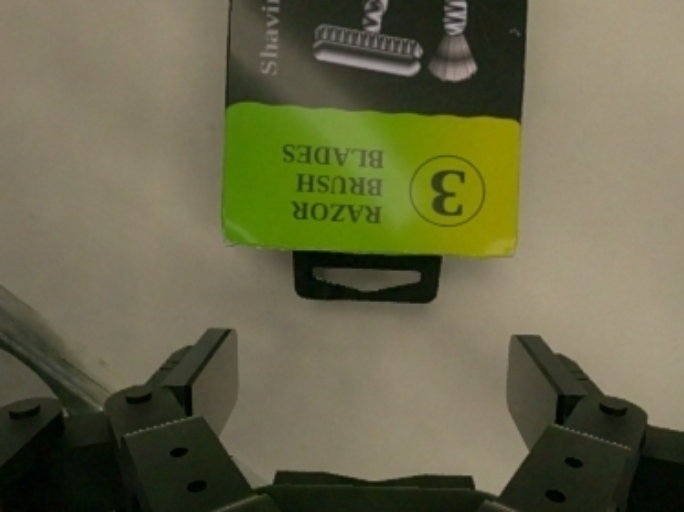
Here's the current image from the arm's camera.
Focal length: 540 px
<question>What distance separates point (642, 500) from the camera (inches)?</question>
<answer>3.9 inches</answer>
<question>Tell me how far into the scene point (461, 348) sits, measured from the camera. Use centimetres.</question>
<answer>23.5 centimetres</answer>
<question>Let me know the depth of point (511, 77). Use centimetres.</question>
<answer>17.3 centimetres</answer>
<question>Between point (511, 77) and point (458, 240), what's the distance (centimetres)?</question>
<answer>5.6 centimetres</answer>
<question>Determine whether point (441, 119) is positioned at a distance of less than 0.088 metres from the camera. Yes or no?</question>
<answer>no</answer>
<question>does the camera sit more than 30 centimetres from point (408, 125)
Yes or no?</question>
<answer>no</answer>
